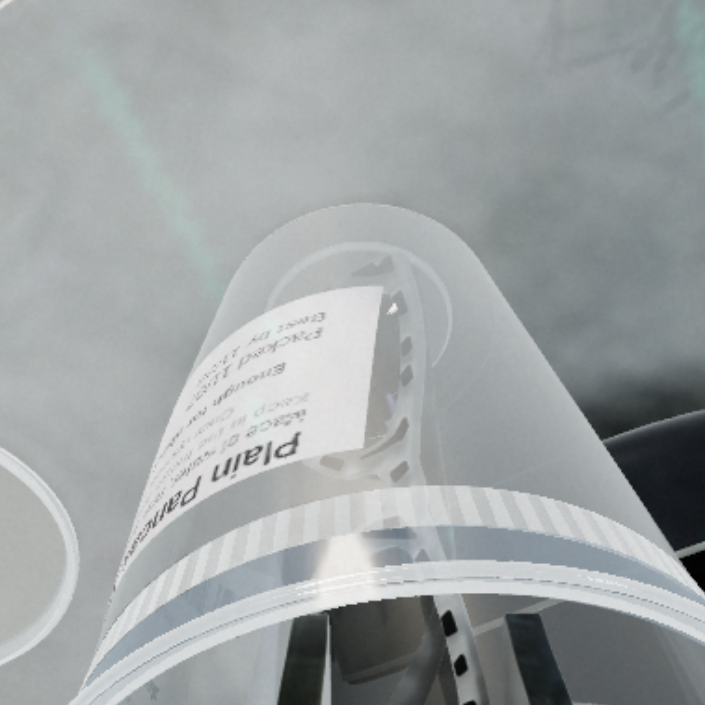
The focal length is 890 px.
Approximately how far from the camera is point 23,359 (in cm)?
24.8

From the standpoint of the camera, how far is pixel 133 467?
27.3 centimetres

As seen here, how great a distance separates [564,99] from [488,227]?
3.9cm

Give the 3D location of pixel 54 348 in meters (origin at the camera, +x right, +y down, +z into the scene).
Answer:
(-0.081, -0.002, 0.247)

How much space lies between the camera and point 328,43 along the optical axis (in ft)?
0.66

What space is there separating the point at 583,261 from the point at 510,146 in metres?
0.04

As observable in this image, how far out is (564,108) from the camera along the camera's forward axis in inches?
8.34

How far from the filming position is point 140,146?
0.21 metres

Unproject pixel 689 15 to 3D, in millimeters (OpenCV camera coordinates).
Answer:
(79, -79, 199)

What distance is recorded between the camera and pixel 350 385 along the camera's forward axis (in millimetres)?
144

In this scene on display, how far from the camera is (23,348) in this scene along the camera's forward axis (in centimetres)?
24.6

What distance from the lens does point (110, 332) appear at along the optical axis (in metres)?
0.24

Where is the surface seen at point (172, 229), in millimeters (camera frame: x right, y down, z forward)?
(-46, -32, 227)

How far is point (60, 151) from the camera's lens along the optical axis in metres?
0.21
